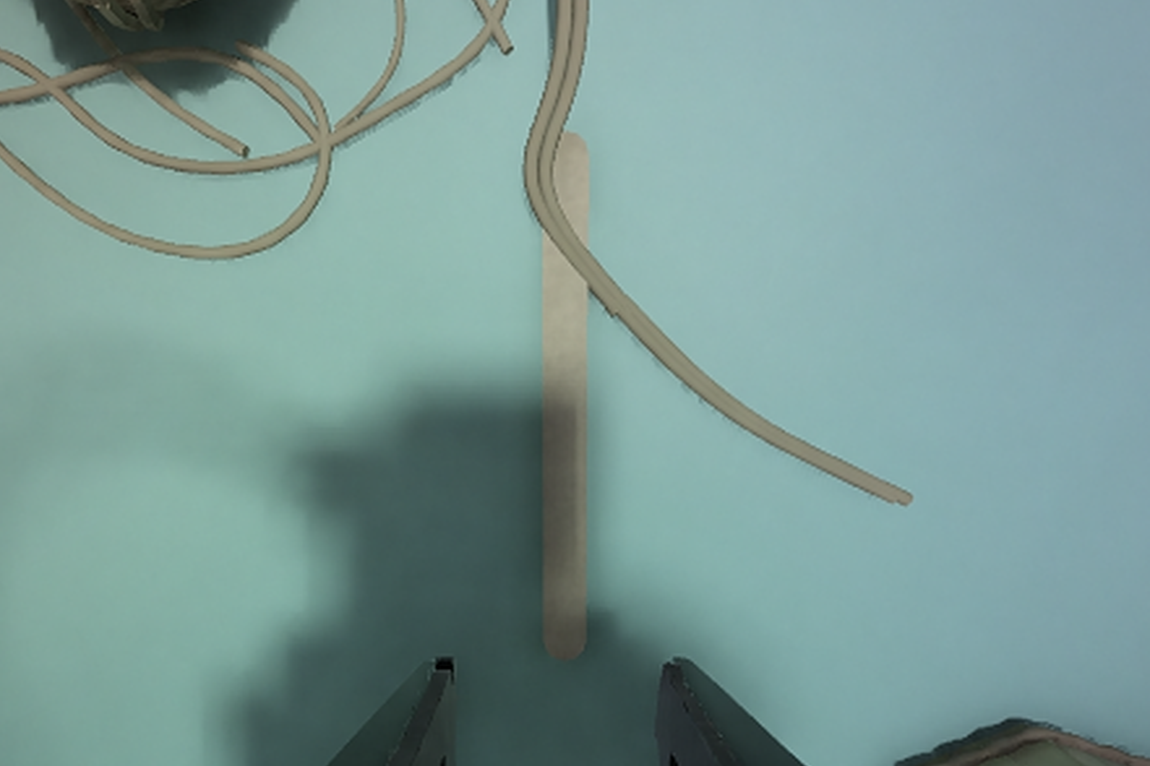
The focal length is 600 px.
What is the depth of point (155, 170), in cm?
13.2
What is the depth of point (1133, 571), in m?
0.13
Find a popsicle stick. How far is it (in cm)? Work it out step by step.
Position in the image: (559, 582)
Opposite edges: (564, 255), (564, 661)
Apparent span = 661 - 255 = 406 px
Real span ≈ 9.0 cm
Depth = focal length × real span / apparent span = 600 × 9.0 / 406 = 13.3 cm
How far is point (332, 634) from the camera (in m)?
0.14
